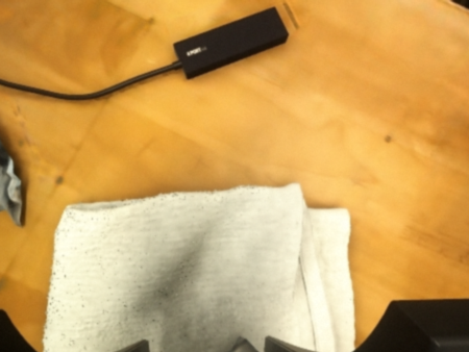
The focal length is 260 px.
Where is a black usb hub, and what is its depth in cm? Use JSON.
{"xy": [266, 27], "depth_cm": 21.2}
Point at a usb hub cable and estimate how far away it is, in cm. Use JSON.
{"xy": [174, 65], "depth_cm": 20.5}
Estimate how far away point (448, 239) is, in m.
0.211
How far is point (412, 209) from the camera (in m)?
0.212
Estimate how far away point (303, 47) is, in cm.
22.4
